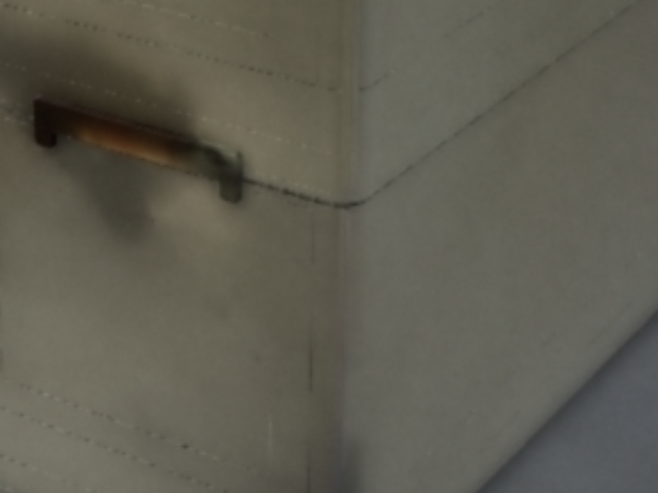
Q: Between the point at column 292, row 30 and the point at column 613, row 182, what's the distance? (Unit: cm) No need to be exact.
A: 41 cm
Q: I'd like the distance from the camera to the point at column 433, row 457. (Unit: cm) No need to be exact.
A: 132 cm
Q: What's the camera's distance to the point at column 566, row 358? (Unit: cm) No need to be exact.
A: 147 cm
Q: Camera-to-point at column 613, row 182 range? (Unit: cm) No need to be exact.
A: 146 cm
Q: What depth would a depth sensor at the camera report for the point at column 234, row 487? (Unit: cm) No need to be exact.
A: 127 cm
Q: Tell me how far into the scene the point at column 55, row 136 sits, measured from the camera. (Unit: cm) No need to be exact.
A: 123 cm
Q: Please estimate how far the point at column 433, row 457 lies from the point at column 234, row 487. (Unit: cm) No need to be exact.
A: 13 cm
